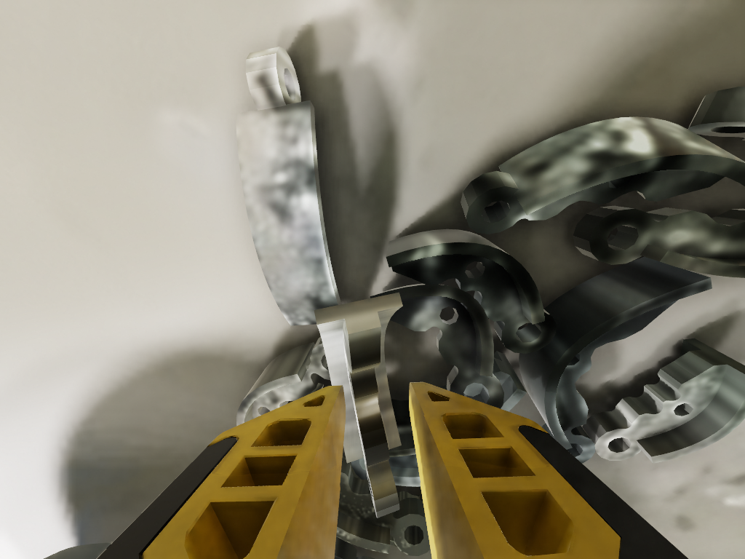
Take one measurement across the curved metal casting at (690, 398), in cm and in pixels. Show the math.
Physical size ~ 5.3 cm
Endpoints: (616, 460), (736, 361)
Size in pixels = sqrt((736 - 616)**2 + (460 - 361)**2) = 156 px
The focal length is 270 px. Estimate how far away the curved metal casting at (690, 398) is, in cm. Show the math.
Depth = focal length * physical size / size in pixels = 270 * 5.3 / 156 = 9.2 cm
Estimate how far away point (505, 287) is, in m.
0.085
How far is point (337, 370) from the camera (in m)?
0.097
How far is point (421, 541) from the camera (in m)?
0.107
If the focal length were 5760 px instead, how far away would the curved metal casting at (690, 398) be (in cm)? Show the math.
Depth = focal length * physical size / size in pixels = 5760 * 5.3 / 156 = 195.7 cm
